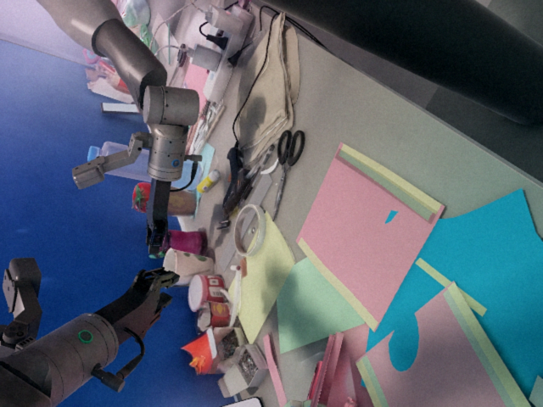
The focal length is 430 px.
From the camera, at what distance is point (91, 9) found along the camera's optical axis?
68.1cm

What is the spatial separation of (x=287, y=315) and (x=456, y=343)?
265mm

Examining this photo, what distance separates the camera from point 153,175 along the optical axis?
69.6 centimetres

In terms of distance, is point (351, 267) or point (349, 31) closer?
point (351, 267)

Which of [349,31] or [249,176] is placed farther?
[249,176]

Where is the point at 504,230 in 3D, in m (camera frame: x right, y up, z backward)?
(0.193, -0.022, -0.355)

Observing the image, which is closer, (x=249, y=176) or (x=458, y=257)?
(x=458, y=257)

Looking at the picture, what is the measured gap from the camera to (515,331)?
33.5cm

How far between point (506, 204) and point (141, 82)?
21.34 inches

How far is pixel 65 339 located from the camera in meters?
0.380

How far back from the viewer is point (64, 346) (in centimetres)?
37.3

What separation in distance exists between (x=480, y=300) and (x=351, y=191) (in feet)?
0.673

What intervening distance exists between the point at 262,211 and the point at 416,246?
313 mm

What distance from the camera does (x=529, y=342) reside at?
325mm

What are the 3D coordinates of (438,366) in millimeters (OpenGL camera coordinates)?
(150, -147, -385)

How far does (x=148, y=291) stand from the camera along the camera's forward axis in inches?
19.88

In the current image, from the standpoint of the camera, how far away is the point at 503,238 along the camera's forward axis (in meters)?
0.355
